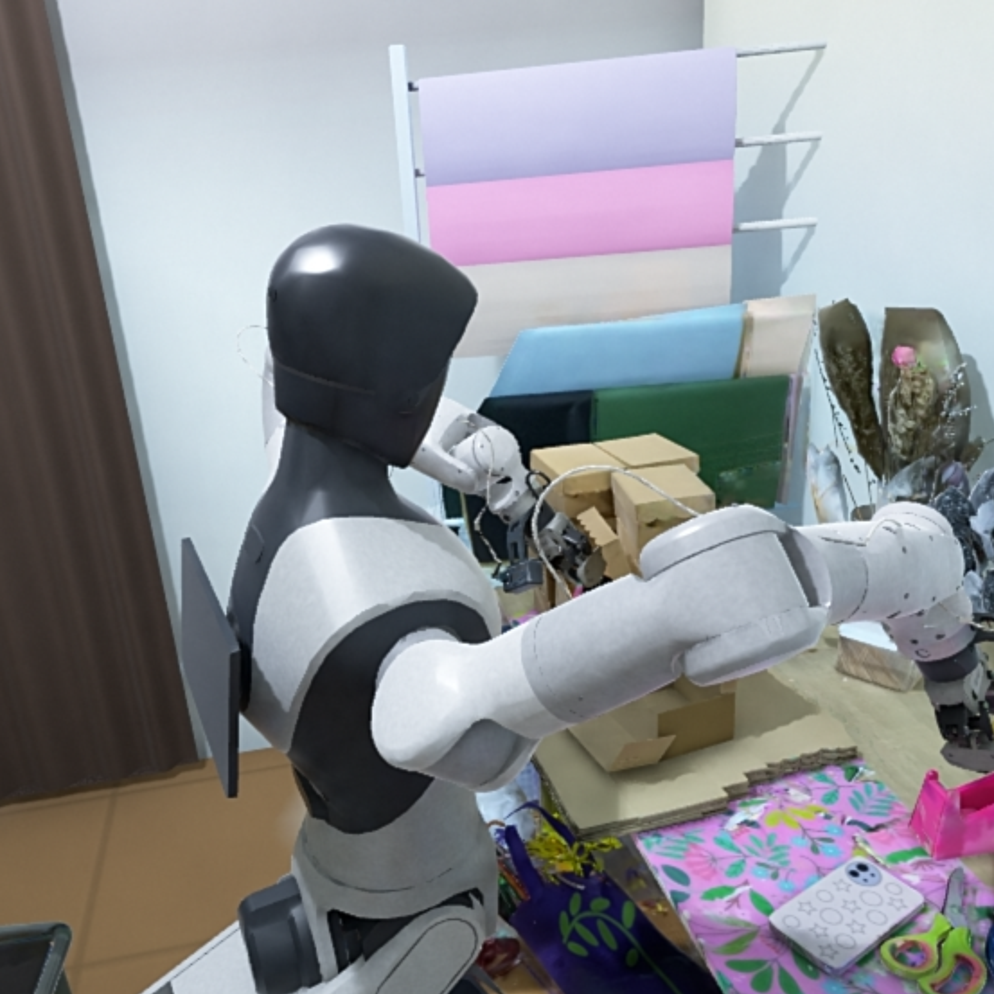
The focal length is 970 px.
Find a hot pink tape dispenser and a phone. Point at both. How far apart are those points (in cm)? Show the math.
Hot pink tape dispenser: pixel (953, 825), depth ≈ 103.5 cm
Phone: pixel (845, 935), depth ≈ 95.4 cm
Gap across the image ≈ 17.2 cm
Depth gap = 103.5 - 95.4 = 8.1 cm
Total distance = sqrt(gap across the image^2 + depth gap^2) = sqrt(17.2^2 + 8.1^2) = 19.0 cm
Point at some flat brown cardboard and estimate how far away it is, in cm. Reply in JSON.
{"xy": [691, 779], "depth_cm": 118.2}
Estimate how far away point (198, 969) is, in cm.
129.3
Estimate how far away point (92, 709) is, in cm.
254.2
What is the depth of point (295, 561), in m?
0.95
